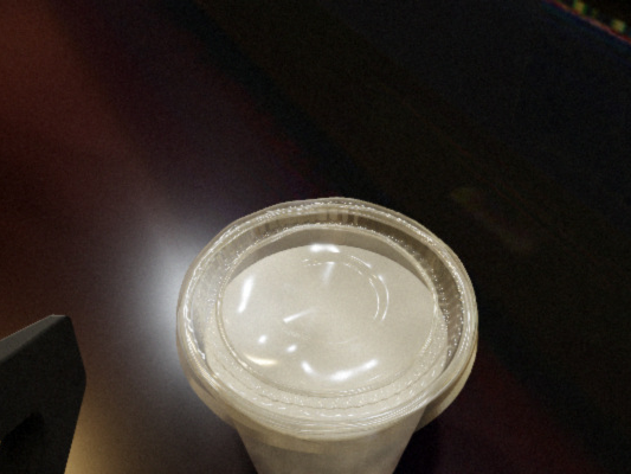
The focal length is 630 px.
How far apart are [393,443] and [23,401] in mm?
125

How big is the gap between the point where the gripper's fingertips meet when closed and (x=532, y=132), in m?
0.279

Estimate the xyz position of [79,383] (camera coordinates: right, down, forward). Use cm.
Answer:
(-3.7, 2.3, 10.1)

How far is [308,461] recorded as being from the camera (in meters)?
0.181

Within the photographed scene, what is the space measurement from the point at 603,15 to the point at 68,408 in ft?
0.910

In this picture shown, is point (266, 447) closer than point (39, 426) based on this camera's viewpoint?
No

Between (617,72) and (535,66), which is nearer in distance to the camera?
(617,72)

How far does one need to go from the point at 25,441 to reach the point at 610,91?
285mm

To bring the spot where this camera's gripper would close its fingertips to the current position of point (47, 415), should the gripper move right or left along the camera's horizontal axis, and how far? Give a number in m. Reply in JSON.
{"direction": "left", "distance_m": 0.045}

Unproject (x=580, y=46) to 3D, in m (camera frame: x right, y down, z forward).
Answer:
(0.125, -0.090, 0.297)

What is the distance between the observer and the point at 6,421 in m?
0.079

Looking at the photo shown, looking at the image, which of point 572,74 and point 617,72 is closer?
point 617,72

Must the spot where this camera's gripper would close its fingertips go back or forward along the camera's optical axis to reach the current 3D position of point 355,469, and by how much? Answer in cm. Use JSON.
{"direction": "forward", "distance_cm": 8.8}

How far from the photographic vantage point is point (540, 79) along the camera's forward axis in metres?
0.326

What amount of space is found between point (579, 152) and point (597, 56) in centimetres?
5.0

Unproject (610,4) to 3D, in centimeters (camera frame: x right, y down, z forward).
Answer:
(13.0, -10.2, 27.6)

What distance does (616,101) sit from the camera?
0.290 m

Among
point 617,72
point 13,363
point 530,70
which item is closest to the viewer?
point 13,363

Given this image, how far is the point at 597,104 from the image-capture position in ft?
0.984

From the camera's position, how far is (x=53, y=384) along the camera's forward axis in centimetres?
9.2

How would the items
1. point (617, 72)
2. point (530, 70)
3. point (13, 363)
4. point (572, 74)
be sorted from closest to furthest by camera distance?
point (13, 363) → point (617, 72) → point (572, 74) → point (530, 70)

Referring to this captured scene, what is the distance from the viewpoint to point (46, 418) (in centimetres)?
9.0

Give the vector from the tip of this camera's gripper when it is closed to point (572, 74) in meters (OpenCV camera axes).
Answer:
(0.118, -0.097, 0.206)

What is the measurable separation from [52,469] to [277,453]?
0.328 feet

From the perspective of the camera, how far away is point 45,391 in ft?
0.292

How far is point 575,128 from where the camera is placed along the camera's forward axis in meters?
0.316
